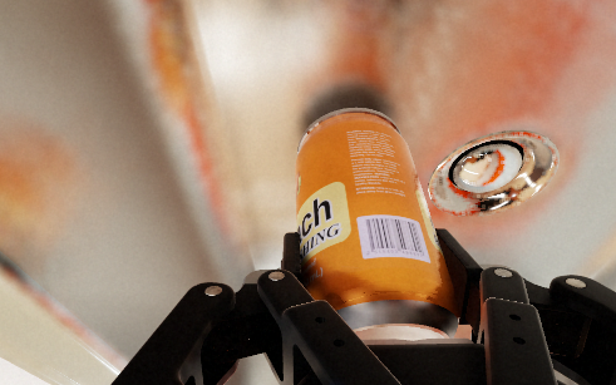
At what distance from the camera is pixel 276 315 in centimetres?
10.4

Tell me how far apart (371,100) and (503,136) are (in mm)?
78

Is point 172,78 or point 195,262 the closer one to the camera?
point 172,78

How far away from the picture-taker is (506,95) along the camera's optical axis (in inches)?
7.70

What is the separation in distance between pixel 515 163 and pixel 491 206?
0.039m

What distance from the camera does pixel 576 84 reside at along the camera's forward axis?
0.192 metres

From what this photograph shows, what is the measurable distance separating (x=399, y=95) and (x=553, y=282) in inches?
4.27

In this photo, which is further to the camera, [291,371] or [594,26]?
[594,26]

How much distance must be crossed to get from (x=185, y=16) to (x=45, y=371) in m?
0.142

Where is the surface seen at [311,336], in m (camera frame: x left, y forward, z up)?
(-0.001, 0.087, -0.032)

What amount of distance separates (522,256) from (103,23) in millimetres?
308

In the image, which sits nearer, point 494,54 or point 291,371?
point 291,371

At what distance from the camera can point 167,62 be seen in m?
0.168

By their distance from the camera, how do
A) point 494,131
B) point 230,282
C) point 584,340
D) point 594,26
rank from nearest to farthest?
point 584,340, point 594,26, point 494,131, point 230,282

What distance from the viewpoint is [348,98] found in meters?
0.193

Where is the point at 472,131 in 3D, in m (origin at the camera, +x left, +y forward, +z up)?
(-0.086, 0.212, 0.032)

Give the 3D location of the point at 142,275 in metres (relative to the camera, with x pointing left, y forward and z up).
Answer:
(0.067, 0.158, -0.034)

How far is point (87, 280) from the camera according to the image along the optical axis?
120mm

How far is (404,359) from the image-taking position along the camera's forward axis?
0.293 feet

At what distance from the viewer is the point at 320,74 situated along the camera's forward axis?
182 millimetres

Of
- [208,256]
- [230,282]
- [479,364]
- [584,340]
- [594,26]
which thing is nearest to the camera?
[479,364]

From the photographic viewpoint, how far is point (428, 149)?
0.221 m

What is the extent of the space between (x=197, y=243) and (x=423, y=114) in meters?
0.146
